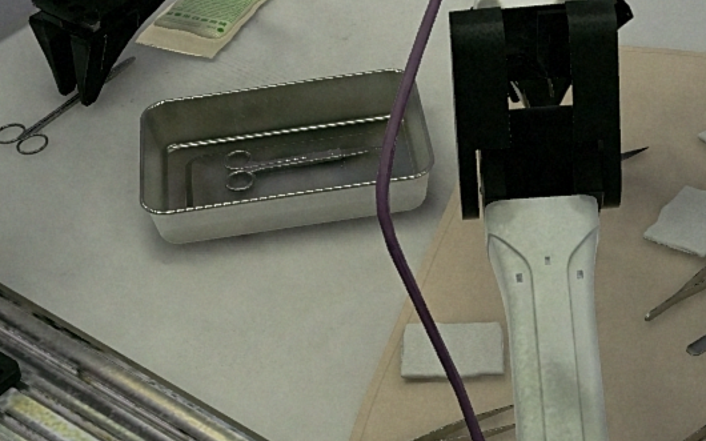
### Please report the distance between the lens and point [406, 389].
about 104.3 centimetres

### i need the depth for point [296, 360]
about 108.0 centimetres

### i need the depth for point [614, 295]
about 109.6 centimetres

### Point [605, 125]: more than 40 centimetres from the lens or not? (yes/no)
yes

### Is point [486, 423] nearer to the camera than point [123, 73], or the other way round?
point [486, 423]

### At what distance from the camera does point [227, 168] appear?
about 125.3 centimetres

